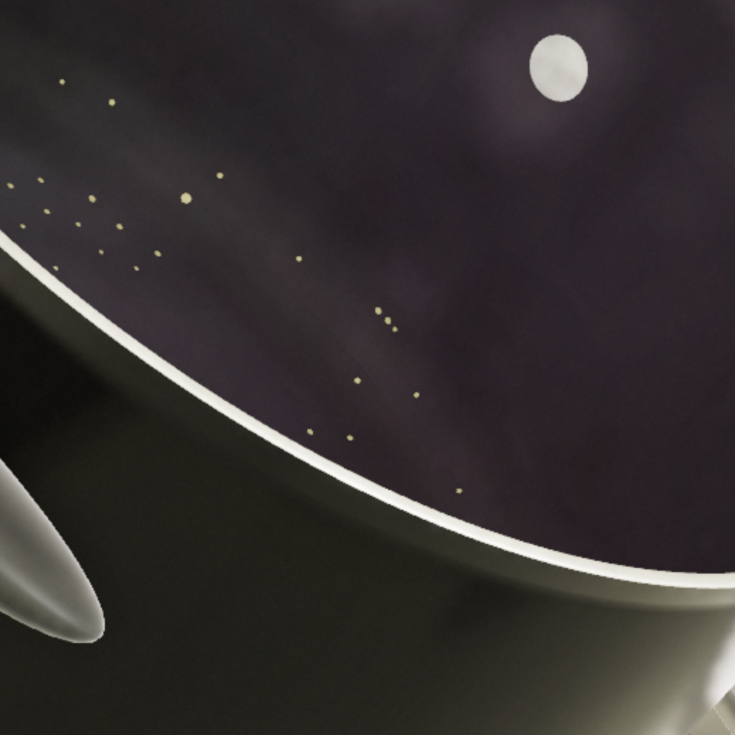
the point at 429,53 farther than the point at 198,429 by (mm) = 210
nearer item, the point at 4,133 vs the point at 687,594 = point at 687,594
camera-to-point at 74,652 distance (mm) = 558
